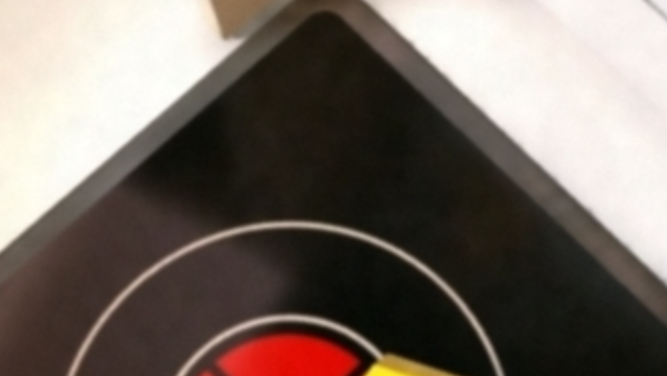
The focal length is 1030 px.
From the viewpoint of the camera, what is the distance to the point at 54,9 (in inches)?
10.93

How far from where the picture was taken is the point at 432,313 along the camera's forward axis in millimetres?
246

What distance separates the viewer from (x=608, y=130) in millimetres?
262

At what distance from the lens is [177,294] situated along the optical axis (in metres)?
0.25

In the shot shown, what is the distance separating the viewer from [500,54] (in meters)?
0.27

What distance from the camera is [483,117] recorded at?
10.27 inches

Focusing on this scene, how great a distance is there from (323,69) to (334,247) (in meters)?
0.05

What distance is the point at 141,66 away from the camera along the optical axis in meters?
0.27

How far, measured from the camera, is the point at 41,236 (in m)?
0.26

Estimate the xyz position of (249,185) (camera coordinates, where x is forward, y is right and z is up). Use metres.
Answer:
(0.257, -0.020, 0.000)

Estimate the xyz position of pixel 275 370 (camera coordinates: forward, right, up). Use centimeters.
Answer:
(24.4, -1.4, -4.3)

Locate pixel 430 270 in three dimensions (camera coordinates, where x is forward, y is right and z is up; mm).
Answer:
(249, 24, -20)

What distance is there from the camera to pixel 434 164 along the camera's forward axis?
25.7cm

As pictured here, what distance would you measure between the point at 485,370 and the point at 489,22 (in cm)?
9.3
